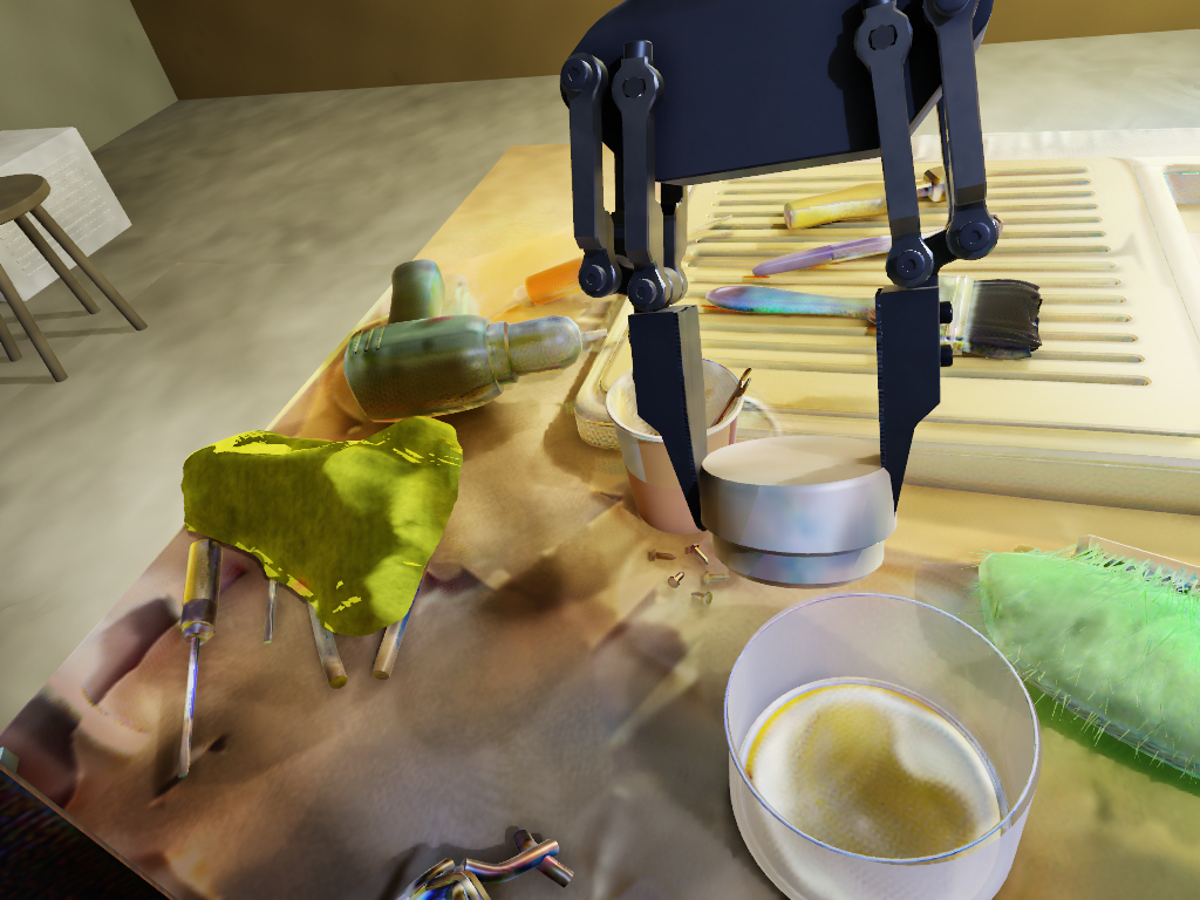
Q: Teleop here, how wide is the short round cylinder so I can set the jaws? Report lengths in cm. Round it.
A: 5 centimetres.
Q: Guess how far the yellow cloth is from the lens.
Options: 20 centimetres | 43 centimetres
A: 43 centimetres
Q: Work out whether the orange screwdriver located at <538, 284> or the short round cylinder is the more distant one.
Options: the orange screwdriver | the short round cylinder
A: the orange screwdriver
